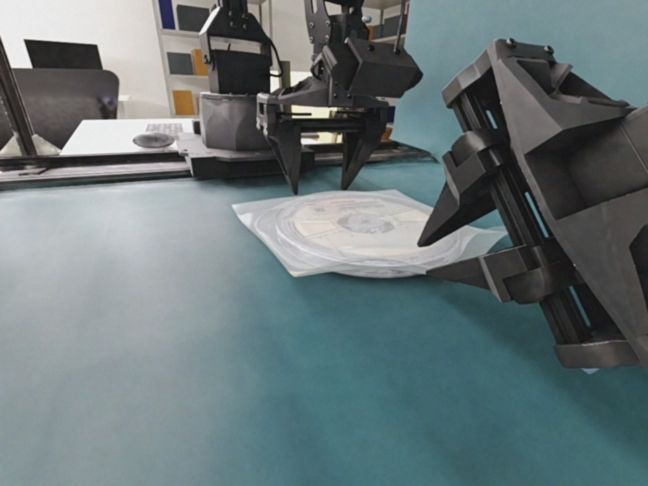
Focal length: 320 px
**Question:** depth check: the point at <582, 261> beyond the mouse at pixel <141, 138>? Yes or no?
**Answer:** No.

**Question:** does the point at <371, 462> sit further than 0.28 m away from the lens
Yes or no?
**Answer:** No.

**Question:** In this photo, does the point at <641, 180> lie less than 0.05 m from the point the shot was taken from? Yes or no?
**Answer:** No.

**Question:** What's the as-the-crow-flies distance from the point at <582, 261> to the mouse at pixel <141, 138>? Give it in m. Roughly is fine. Reply in plain English.
**Answer:** Approximately 0.88 m.

**Question:** From where this photo was taken, how far away is the point at <19, 345>? Give it in m. Roughly is fine. Reply in plain English.
**Answer:** About 0.17 m from the camera.

**Question:** So how far away from us is the point at <250, 324> in this picture? Give it in m. Roughly is fine. Reply in plain English.
**Answer:** Estimated at 0.19 m.

**Question:** Give an estimate of the distance between the point at <626, 306> and the point at <641, 180>. Give it in m. Roughly is fine. Reply in plain English.
**Answer:** That's roughly 0.05 m.

**Question:** please estimate depth for the point at <626, 306>
Give it in m. Roughly is fine. Reply in plain English.
**Answer:** That's 0.11 m.

